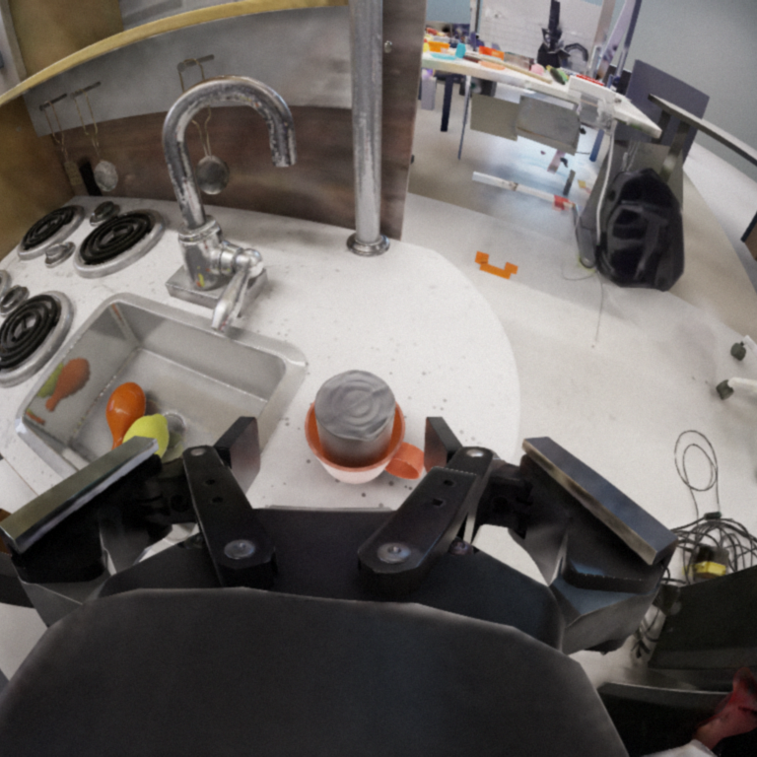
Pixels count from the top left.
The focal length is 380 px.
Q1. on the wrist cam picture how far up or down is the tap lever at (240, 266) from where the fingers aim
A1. up: 3.1 inches

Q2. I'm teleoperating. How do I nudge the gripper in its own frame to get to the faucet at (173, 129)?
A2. left: 4.7 inches, up: 7.0 inches, forward: 3.4 inches

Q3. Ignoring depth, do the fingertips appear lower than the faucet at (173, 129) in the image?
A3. yes

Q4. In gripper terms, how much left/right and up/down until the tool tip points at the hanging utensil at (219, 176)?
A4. left: 5.2 inches, up: 7.0 inches

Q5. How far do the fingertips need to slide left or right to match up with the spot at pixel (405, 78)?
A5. right: 1.8 inches

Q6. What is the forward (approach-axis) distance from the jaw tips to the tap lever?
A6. 6.0 inches

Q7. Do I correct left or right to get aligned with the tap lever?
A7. left

